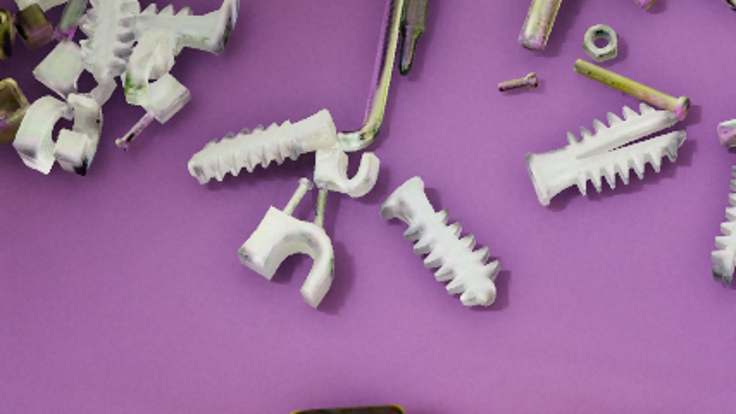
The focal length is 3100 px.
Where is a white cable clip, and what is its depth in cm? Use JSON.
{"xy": [73, 156], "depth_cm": 62.5}
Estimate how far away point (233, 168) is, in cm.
62.3
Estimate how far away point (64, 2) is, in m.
0.649
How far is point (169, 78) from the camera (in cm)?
63.5
